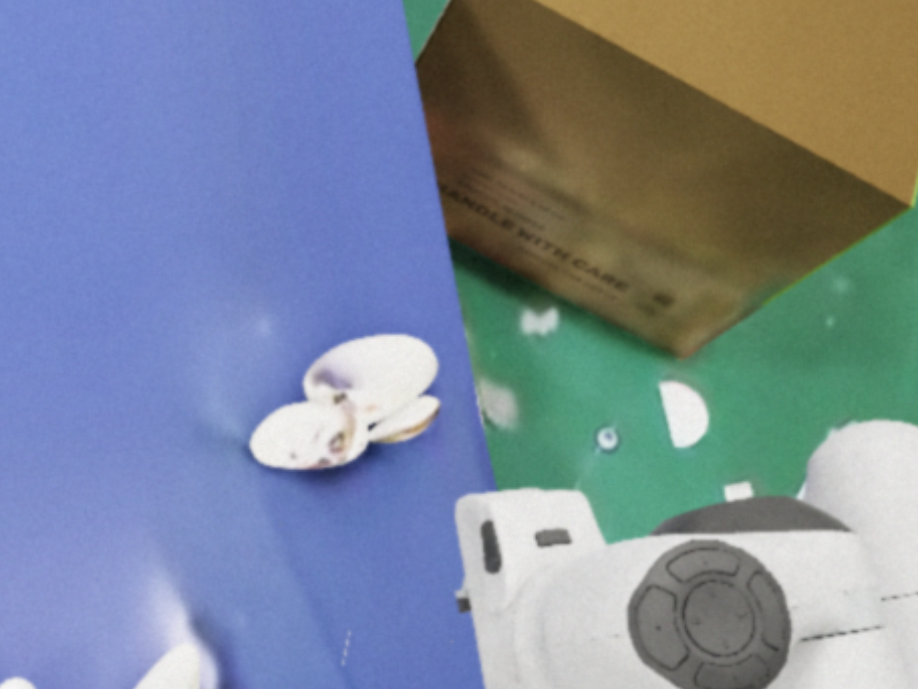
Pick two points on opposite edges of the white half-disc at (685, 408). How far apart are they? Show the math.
True span ≈ 11.5 cm
Opposite edges: (680, 383), (692, 444)
Apparent span = √((692 - 680)² + (444 - 383)²) = 62 px
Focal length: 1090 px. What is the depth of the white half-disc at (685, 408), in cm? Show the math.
Distance = focal length · true span / apparent span = 1090 · 11.5 / 62 = 202.2 cm
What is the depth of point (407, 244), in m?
1.204
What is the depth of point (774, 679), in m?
0.474
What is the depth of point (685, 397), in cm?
201.3
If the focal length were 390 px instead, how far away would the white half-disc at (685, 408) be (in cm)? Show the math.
Distance = focal length · true span / apparent span = 390 · 11.5 / 62 = 72.3 cm
